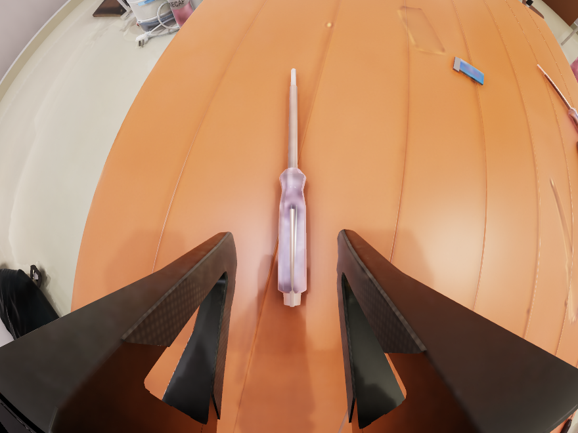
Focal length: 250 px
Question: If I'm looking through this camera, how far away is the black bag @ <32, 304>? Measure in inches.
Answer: 17.9 inches, roughly.

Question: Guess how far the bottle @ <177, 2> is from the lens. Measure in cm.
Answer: Its depth is about 56.7 centimetres.

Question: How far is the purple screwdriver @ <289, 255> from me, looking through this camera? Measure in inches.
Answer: The camera is 4.2 inches from the purple screwdriver @ <289, 255>.

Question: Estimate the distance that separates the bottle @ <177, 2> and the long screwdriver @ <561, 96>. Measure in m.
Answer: Just about 0.985 metres.

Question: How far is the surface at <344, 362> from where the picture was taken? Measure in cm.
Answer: It's roughly 7.0 centimetres from the lens.

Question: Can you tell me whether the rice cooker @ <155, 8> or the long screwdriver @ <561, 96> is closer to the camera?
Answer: The long screwdriver is nearer.

